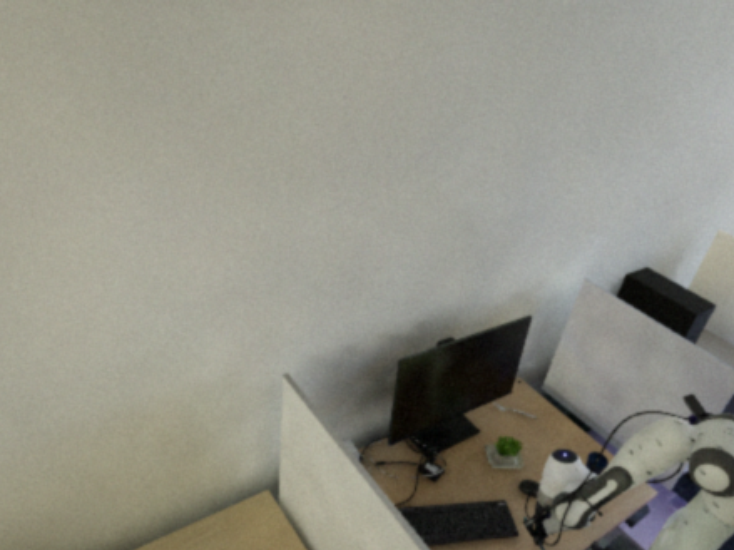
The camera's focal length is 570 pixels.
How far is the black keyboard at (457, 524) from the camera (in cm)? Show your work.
Physical size ≈ 14.0 cm
Opposite edges: (456, 503), (459, 543)
Size in the image = √((459 − 456)² + (543 − 503)²) = 40 px
Depth = focal length × physical size / size in the image = 570 × 14.0 / 40 = 199.5 cm
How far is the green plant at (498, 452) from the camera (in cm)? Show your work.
Physical size ≈ 13.3 cm
Opposite edges: (486, 452), (519, 452)
Size in the image = 519 − 486 = 33 px
Depth = focal length × physical size / size in the image = 570 × 13.3 / 33 = 229.7 cm
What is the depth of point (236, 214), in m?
1.355
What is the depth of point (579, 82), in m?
1.860
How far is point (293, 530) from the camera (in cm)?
180.0
